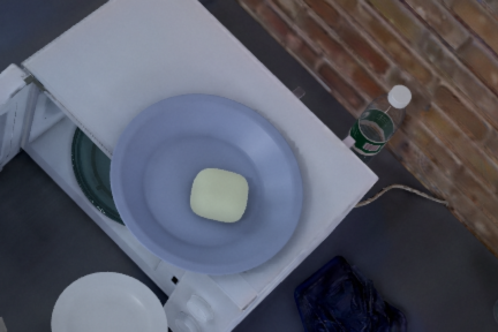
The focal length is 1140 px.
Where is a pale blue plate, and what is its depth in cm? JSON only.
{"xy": [172, 157], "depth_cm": 157.0}
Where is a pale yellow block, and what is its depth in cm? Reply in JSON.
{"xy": [214, 197], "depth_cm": 152.1}
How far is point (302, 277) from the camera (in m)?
1.848
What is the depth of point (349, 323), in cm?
180.9
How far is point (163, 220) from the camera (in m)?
1.526
